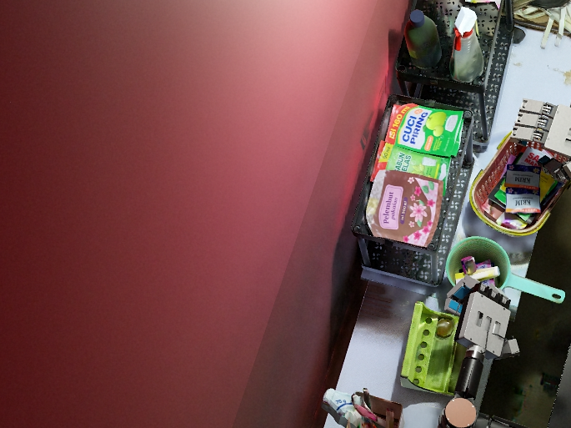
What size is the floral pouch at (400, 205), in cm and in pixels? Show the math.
Physical size ≈ 16.2 cm
Endpoints: (369, 199), (439, 214)
Size in the image = √((439 - 369)² + (214 - 199)²) = 72 px
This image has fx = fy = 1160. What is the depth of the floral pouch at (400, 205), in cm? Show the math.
Distance = focal length × physical size / size in the image = 1160 × 16.2 / 72 = 261.0 cm
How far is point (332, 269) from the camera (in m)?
2.701
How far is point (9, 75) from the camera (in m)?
1.060
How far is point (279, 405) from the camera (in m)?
2.544
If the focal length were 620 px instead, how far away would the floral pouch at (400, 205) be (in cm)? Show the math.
Distance = focal length × physical size / size in the image = 620 × 16.2 / 72 = 139.5 cm
